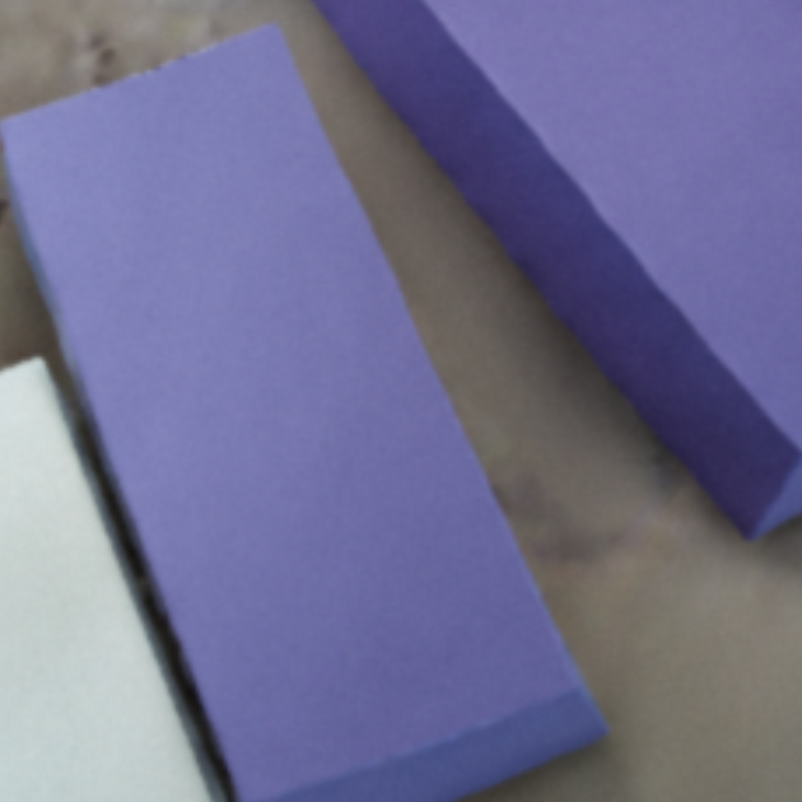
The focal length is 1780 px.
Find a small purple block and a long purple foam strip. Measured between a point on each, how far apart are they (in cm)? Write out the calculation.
Small purple block: pixel (292, 544), depth ≈ 49.6 cm
Long purple foam strip: pixel (754, 124), depth ≈ 54.7 cm
Difference across the image ≈ 19.0 cm
Depth difference = 54.7 - 49.6 = 5.1 cm
Distance = sqrt(difference across the image^2 + depth difference^2) = sqrt(19.0^2 + 5.1^2) = 19.7 cm
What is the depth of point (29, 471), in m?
0.516
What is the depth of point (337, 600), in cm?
48.7
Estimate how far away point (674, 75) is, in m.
0.559
